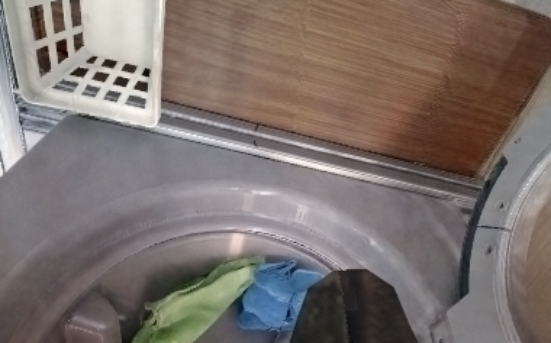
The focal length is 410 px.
Relative to the camera, is pixel x=179, y=313 farther off than pixel x=221, y=340? Answer yes or no.

No

In the actual world, pixel x=260, y=26 is how far from the green cloth seen at x=212, y=298?

I'd say 22.6 centimetres.

Distance between pixel x=483, y=20 and pixel x=179, y=313 please

My estimate is 33.6 centimetres.

Estimate the camera's range to the green cloth seen at x=212, y=298.

The depth is 33.0 centimetres.

Looking at this photo, what's the depth of pixel x=347, y=209?

34.4 centimetres.

